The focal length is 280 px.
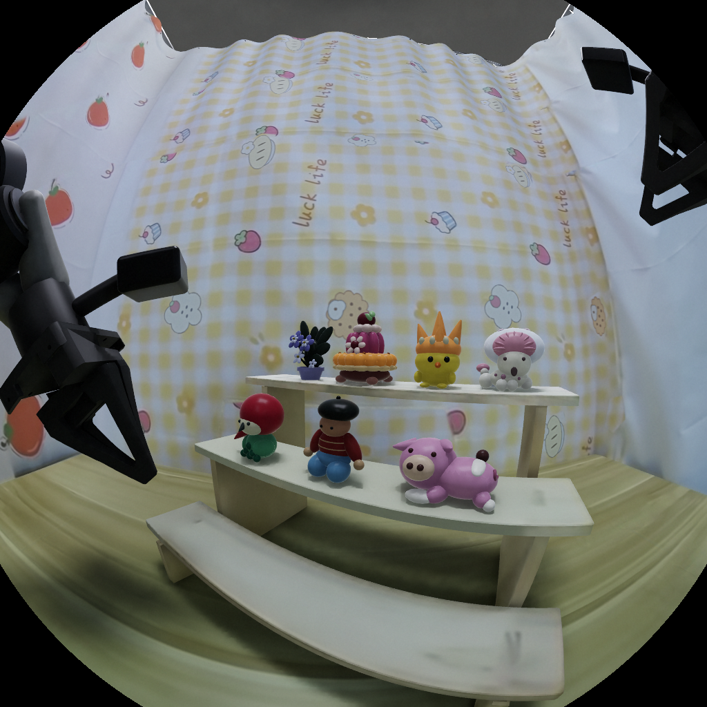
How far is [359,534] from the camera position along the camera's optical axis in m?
0.259

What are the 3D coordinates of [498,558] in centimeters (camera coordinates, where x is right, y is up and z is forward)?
(13.6, -19.4, 19.3)

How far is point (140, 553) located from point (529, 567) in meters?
0.311

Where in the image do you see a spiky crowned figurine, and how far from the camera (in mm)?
(429, 361), 206 mm

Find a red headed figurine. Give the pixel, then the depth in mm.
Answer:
(264, 415), 193 mm

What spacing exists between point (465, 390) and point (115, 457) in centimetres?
24.7

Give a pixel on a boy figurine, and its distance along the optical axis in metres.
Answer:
(335,443), 0.170 metres

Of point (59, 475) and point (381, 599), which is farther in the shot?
point (59, 475)

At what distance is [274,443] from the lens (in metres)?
0.204

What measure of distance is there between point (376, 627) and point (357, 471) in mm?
109

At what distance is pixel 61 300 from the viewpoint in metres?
0.106

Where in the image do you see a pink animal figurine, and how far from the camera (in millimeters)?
(428, 460), 141 millimeters

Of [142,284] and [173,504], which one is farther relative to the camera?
[173,504]

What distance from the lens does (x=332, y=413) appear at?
6.61 inches

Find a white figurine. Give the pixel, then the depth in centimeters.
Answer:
[514, 364], 17.8 centimeters

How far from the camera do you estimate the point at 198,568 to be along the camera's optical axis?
127 mm

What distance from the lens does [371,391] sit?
21.4 centimetres

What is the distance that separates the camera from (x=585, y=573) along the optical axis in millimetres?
134

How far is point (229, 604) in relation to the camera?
14.0 centimetres

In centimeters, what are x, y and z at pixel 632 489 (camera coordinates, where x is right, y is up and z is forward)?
(40.5, -19.8, 23.1)

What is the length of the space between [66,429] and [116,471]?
32.3cm

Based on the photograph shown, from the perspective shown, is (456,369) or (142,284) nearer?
(142,284)
